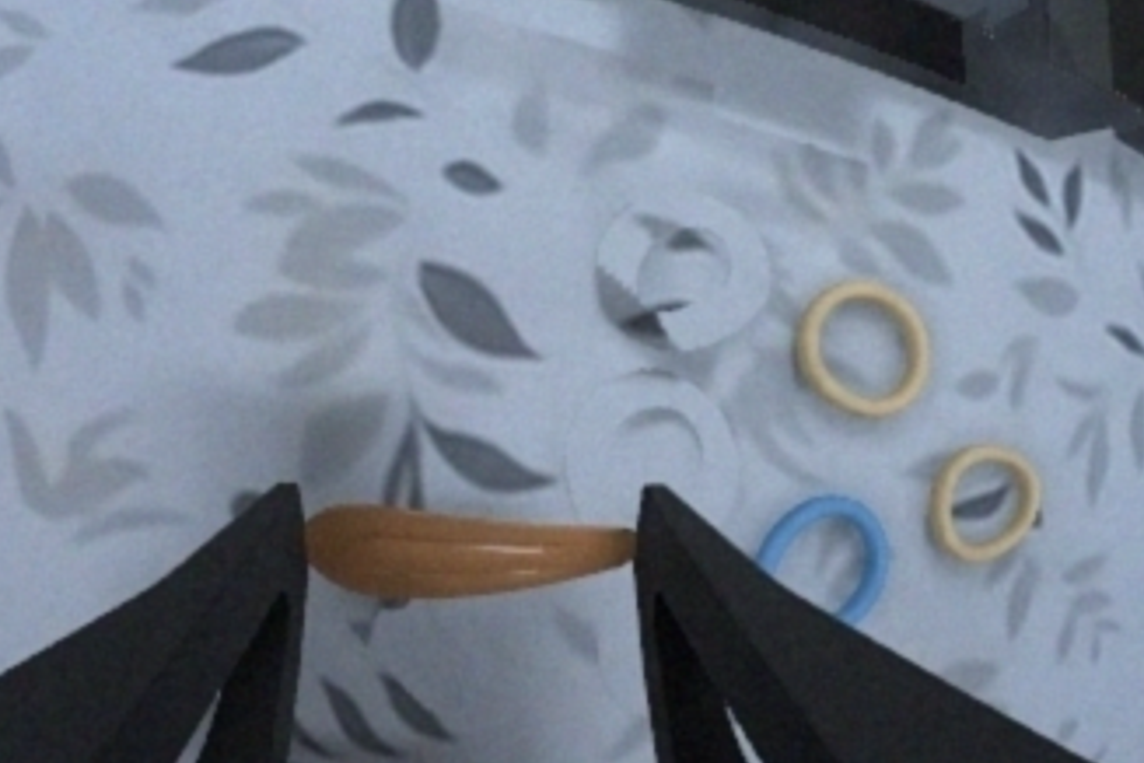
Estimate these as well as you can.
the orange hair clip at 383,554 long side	4.5 centimetres
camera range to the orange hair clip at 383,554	11.1 centimetres
